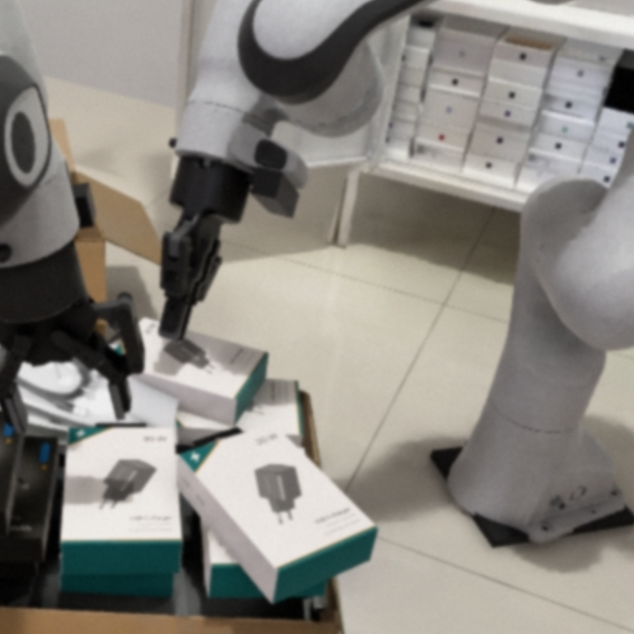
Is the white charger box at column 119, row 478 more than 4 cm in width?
Yes.
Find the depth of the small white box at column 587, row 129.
~141.6 cm.
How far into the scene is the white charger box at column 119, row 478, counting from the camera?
~78.4 cm.
